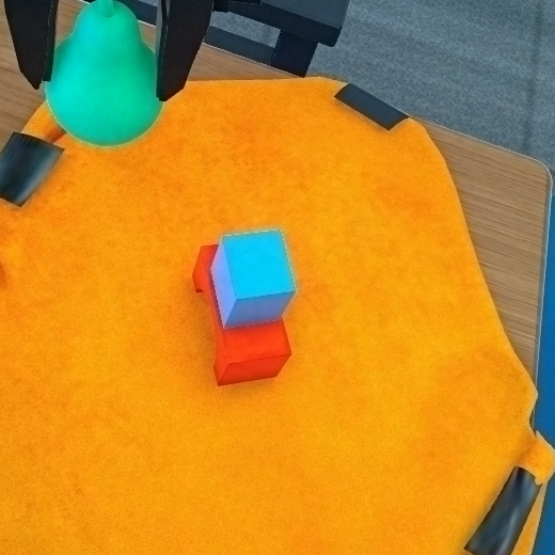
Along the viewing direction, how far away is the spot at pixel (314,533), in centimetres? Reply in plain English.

The spot at pixel (314,533) appears at a camera distance of 34.5 cm.

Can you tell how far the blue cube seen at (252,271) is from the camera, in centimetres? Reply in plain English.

The blue cube seen at (252,271) appears at a camera distance of 32.9 cm.

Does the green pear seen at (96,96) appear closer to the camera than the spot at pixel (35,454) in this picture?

yes

